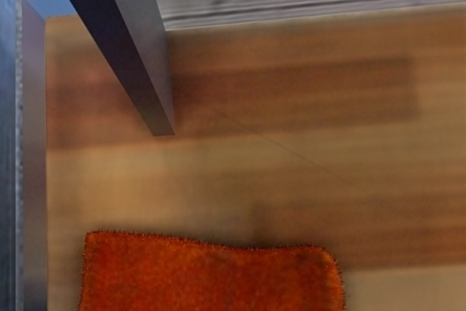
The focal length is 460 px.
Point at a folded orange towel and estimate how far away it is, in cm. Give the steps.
Position in the image: (120, 286)
Edges: (82, 268), (338, 268)
Span in the image = 338 - 82 = 256 px
Real span ≈ 9.9 cm
Distance = focal length * real span / span in the image = 460 * 9.9 / 256 = 17.8 cm
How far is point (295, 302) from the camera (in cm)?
16.4
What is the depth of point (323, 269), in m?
0.163
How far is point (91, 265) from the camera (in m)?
0.185
